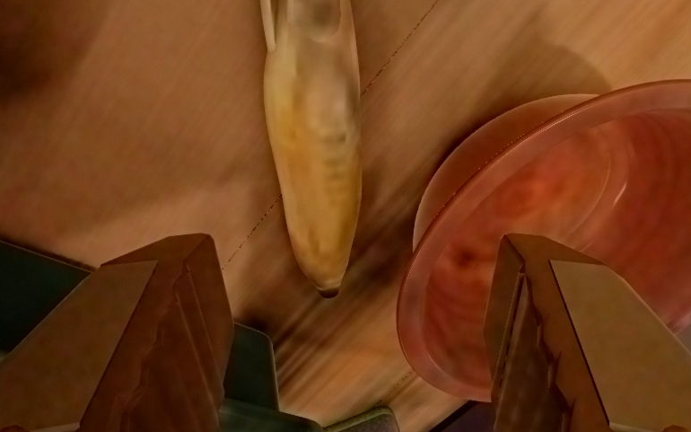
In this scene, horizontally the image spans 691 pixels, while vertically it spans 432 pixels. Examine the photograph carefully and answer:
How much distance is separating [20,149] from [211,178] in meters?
0.068

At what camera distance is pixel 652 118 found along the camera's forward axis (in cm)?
18.7

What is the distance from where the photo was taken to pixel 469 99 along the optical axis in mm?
206

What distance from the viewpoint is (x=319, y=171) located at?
17.7 centimetres

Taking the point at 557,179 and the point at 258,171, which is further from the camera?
the point at 557,179

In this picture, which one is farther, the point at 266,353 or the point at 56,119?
the point at 266,353

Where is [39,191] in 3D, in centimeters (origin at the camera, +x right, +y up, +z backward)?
(-11.9, 1.0, -19.5)

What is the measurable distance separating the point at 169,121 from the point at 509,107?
14.5 centimetres

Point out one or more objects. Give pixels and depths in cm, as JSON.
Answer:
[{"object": "yellow banana", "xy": [316, 70], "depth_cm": 15.8}]

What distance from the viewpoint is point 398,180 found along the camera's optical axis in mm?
224

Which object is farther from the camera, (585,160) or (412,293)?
(585,160)

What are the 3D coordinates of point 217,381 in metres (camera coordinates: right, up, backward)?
(-0.021, -0.027, -0.082)

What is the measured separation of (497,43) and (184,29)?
0.400 feet

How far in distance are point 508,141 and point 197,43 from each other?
0.383 feet

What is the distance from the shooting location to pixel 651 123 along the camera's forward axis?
194mm

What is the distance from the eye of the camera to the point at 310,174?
17.8 cm

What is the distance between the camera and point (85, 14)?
0.533 feet

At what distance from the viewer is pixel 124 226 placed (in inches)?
8.31
